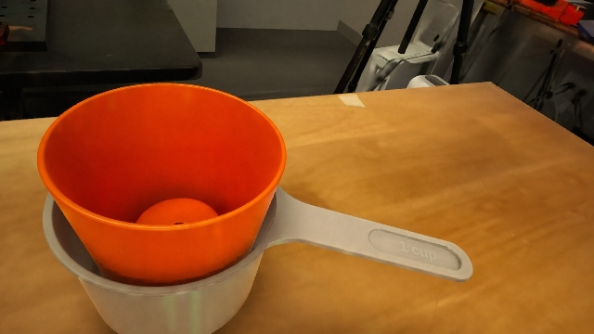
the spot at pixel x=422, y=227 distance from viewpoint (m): 0.231
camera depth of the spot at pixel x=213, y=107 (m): 0.145
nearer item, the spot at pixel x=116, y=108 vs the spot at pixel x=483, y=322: spot at pixel x=116, y=108
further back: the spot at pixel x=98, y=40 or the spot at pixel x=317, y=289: spot at pixel x=98, y=40
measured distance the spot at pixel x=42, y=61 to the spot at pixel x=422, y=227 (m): 0.377
